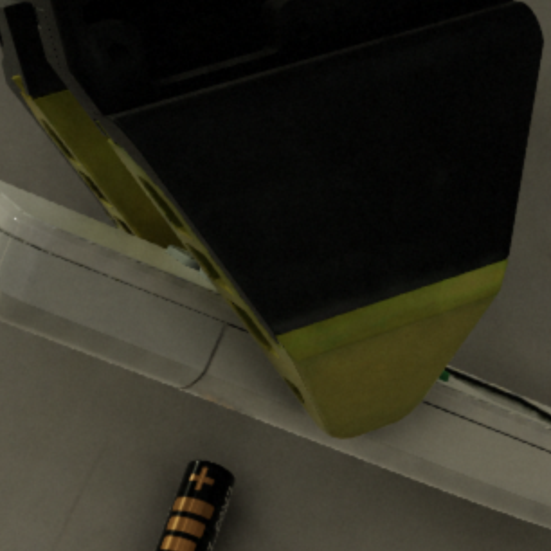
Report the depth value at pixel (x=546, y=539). Roughly 13.0 inches.
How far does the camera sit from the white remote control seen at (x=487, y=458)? Estimated at 10.6 inches.
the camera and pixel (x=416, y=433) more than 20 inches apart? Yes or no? no
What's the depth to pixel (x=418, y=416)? 10.4 inches.
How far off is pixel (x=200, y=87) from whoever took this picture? It's 8.8 inches away.
